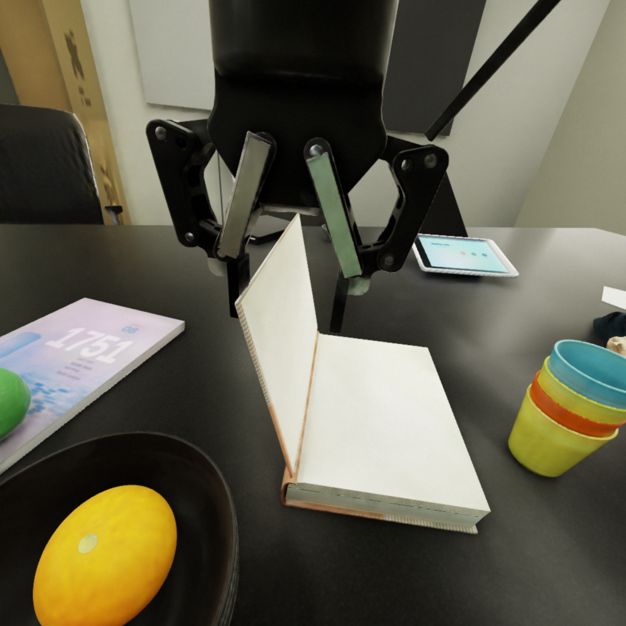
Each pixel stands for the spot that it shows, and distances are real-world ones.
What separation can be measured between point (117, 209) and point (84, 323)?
1195 mm

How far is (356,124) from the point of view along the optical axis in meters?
0.129

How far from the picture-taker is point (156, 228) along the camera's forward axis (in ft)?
3.292

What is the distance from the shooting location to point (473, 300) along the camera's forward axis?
2.360 ft

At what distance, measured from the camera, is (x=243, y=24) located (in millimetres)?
99

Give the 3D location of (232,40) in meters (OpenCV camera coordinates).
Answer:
(-0.028, -0.095, 0.104)

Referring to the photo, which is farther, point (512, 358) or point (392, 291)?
point (392, 291)

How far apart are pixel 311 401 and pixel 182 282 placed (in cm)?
46.9

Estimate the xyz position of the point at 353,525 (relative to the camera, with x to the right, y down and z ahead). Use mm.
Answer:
(37, 197, 273)

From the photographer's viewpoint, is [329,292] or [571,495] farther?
[329,292]

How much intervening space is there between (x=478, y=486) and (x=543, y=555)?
77mm

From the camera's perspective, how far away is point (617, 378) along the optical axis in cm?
30.0

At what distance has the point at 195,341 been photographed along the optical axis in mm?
490

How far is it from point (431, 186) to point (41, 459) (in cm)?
29.7

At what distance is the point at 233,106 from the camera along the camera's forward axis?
132mm

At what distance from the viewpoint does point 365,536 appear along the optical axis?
266 millimetres

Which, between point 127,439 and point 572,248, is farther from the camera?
point 572,248

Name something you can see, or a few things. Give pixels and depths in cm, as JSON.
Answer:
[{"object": "yellow cup", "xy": [550, 388], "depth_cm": 29.4}, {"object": "white tablet", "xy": [481, 259], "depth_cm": 83.5}, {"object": "open book", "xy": [344, 442], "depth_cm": 30.5}, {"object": "yellow rounded fruit", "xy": [93, 555], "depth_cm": 16.5}, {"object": "orange cup", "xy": [578, 421], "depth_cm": 27.9}, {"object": "blue cup", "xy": [583, 375], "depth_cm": 26.5}]
